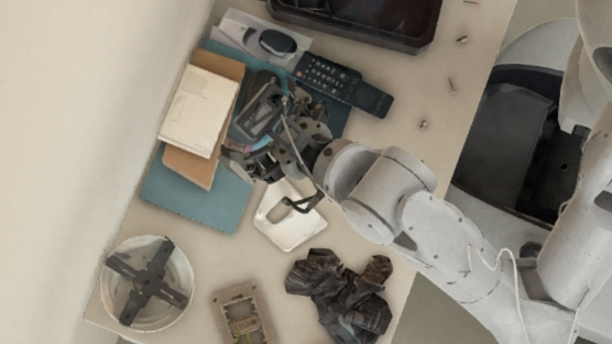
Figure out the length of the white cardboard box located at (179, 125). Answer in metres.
Approximately 0.13 m

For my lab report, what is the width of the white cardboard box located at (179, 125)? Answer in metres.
Approximately 0.09 m

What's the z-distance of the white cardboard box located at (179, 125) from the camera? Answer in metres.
Approximately 2.03 m

